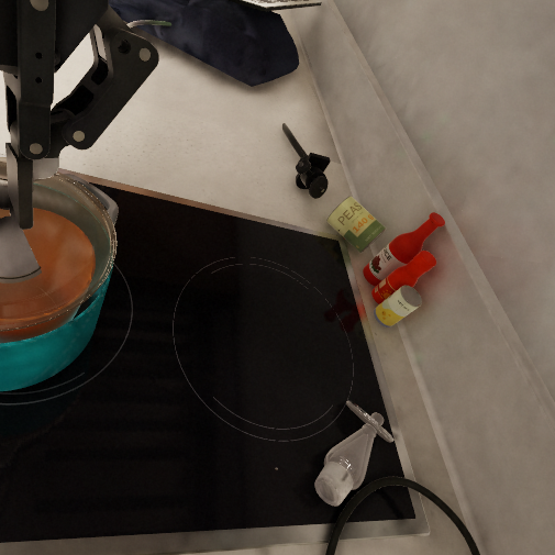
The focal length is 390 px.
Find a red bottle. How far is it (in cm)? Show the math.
Position in the image: (384, 259)
Edges: (368, 281), (439, 215)
Span in the image = sqrt((439 - 368)^2 + (281 - 215)^2) = 97 px
Actual span: about 10.8 cm
Depth = focal length * actual span / span in the image = 390 * 10.8 / 97 = 43.4 cm
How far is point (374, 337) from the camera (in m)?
0.40
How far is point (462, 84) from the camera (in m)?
0.44
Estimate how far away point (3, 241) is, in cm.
18.2
